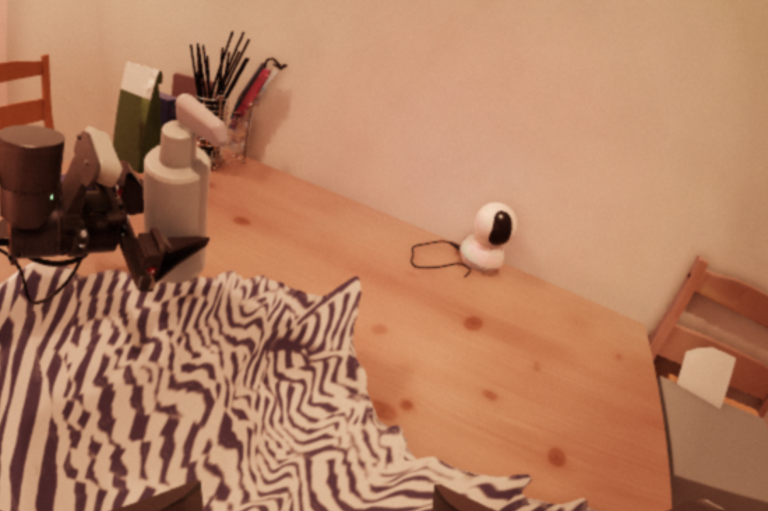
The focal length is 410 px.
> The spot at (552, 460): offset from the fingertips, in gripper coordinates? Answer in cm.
It's 24.9 cm to the right, 15.1 cm down and 28.1 cm forward in the gripper's frame.
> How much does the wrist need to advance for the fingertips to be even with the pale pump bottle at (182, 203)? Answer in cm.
About 24.6 cm.
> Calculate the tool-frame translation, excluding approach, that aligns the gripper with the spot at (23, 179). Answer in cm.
The sideways and vertical offset from the gripper's axis to the spot at (23, 179) is 23.7 cm to the left and 13.5 cm up.
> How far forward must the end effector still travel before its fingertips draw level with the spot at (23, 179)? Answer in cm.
13.8 cm in the pointing direction.
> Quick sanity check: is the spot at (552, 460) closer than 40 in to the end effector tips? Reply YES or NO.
YES.
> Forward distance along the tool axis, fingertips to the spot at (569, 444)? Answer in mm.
300 mm more.
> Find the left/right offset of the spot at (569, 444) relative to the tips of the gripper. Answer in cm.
From here, 28.2 cm to the right.
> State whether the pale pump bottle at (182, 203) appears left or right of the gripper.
left
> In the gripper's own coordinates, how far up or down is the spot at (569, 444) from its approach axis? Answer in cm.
In the gripper's own frame, the vertical correction needed to align with the spot at (569, 444) is 14.6 cm down.
